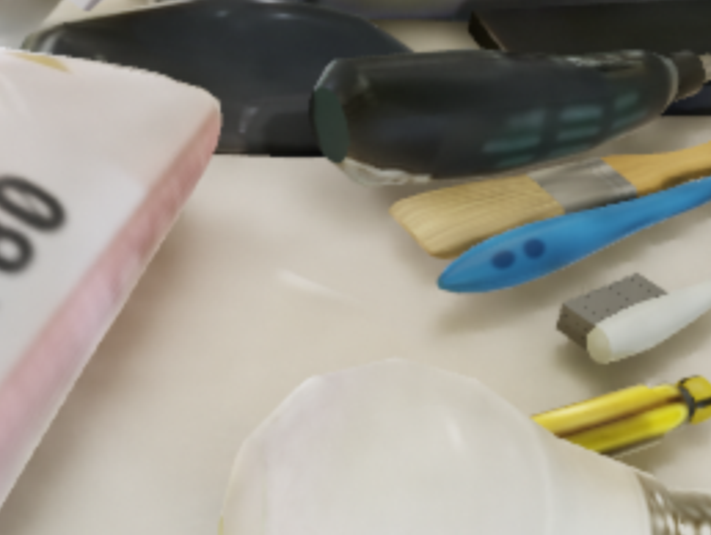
### Relative to the camera, is point column 301, row 144 farther off than point column 34, row 260? (Y/N)
Y.

### Which one is closer up, point column 39, row 136 or point column 472, row 426?
Point column 472, row 426.

### Does the camera see point column 516, row 133 from a shorter distance than point column 296, row 434? (Y/N)
N.

### Report the point-to-point distance between point column 39, row 136 and point column 296, row 434. (Unit: cm)
7.8 cm.

